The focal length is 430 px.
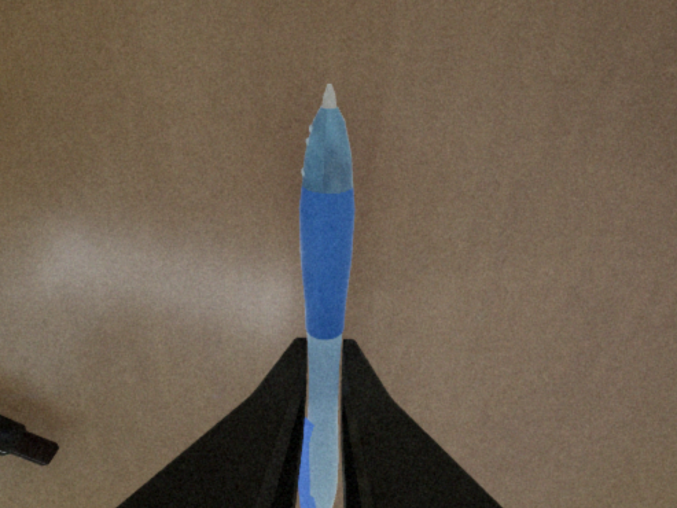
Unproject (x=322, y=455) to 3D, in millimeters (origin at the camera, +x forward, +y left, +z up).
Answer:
(122, 5, -57)

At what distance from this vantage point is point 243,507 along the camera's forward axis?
0.052 meters

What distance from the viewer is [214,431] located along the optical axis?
0.067m

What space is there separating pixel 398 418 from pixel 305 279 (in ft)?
0.115

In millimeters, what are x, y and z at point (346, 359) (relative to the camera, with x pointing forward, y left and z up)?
(98, -2, -24)

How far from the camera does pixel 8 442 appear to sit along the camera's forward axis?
0.147m

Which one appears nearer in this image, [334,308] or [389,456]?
[389,456]

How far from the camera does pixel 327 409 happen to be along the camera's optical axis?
11.4 cm

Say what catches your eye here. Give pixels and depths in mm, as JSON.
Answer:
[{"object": "blue ballpoint pen", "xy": [322, 236], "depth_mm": 85}]

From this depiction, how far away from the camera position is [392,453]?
6.3cm

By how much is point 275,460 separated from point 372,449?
0.050 ft

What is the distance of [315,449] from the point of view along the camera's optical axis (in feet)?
0.400

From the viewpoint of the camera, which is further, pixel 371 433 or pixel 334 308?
pixel 334 308

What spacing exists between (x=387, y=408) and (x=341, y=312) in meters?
0.027

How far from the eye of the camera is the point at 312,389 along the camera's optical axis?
11.2 centimetres

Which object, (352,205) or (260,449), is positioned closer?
(260,449)

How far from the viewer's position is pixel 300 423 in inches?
4.03
